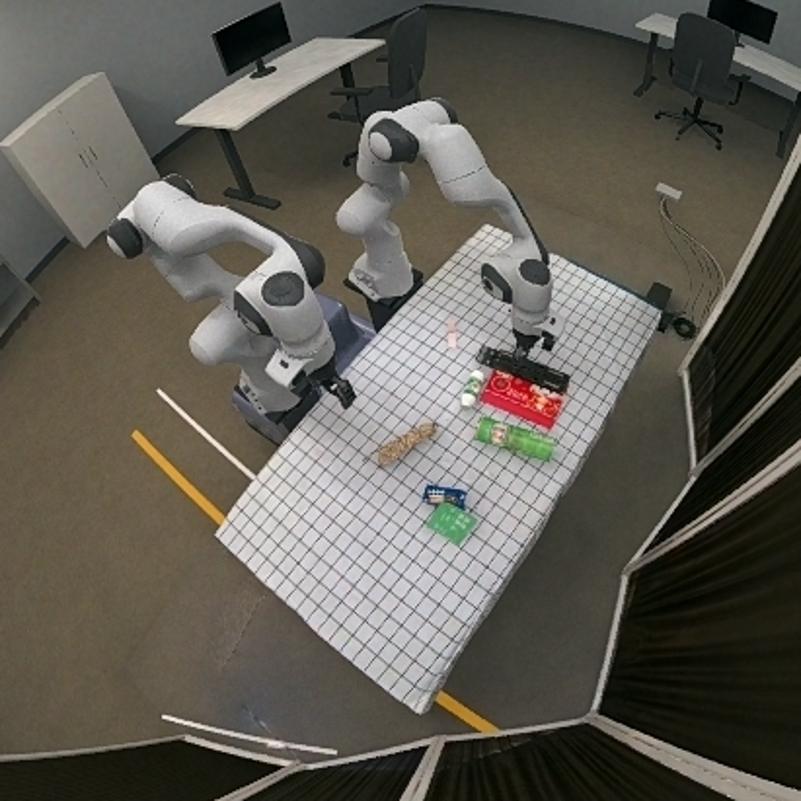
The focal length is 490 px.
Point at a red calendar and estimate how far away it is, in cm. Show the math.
Location: (529, 404)
Edges: (489, 381), (559, 410)
Span in the image = √((559 − 489)² + (410 − 381)²) = 76 px
Physical span ≈ 20.6 cm
Distance = focal length × physical span / span in the image = 490 × 20.6 / 76 = 132.8 cm
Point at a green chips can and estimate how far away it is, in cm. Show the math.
Location: (486, 427)
Edges: (476, 426), (553, 450)
Span in the image = √((553 − 476)² + (450 − 426)²) = 81 px
Physical span ≈ 20.1 cm
Distance = focal length × physical span / span in the image = 490 × 20.1 / 81 = 121.6 cm
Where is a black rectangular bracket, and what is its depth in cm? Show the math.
Location: (550, 381)
Edges: (479, 351), (566, 386)
Span in the image = √((566 − 479)² + (386 − 351)²) = 94 px
Physical span ≈ 26.3 cm
Distance = focal length × physical span / span in the image = 490 × 26.3 / 94 = 137.1 cm
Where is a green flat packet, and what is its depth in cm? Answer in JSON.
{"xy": [451, 525], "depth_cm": 116.8}
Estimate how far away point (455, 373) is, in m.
1.353
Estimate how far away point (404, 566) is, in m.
1.151
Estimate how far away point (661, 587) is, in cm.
127.7
